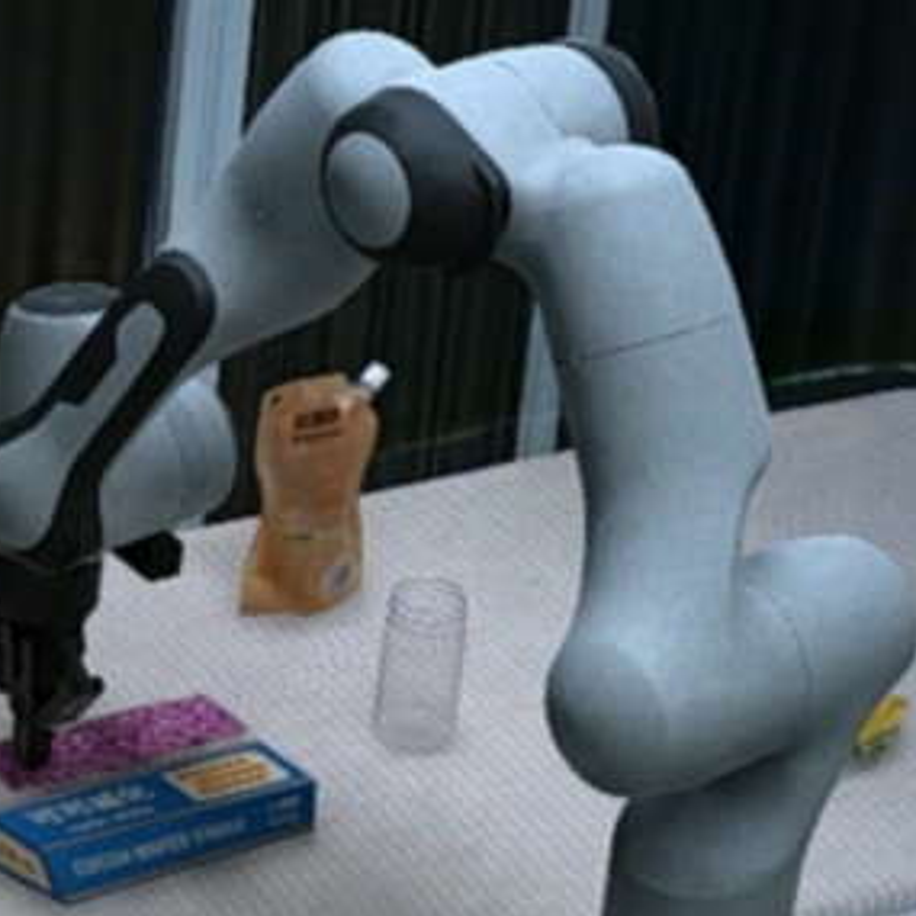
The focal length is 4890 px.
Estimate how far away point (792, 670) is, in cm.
273.8
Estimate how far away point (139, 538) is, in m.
3.23
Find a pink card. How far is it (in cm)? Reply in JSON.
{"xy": [149, 724], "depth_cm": 336.4}
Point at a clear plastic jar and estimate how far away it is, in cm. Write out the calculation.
Pixel: (429, 699)
Edges: (411, 748), (431, 581)
Apparent span = sqrt((431 - 411)**2 + (748 - 581)**2) = 168 px
Real span ~ 11.6 cm
Depth = focal length * real span / apparent span = 4890 * 11.6 / 168 = 337.6 cm
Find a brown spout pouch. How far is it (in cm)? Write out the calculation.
Pixel: (313, 528)
Edges: (298, 616), (320, 376)
Apparent span = sqrt((320 - 298)**2 + (616 - 376)**2) = 241 px
Real span ~ 18.1 cm
Depth = focal length * real span / apparent span = 4890 * 18.1 / 241 = 367.3 cm
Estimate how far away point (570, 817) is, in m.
3.31
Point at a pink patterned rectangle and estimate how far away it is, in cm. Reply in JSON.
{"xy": [75, 756], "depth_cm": 332.3}
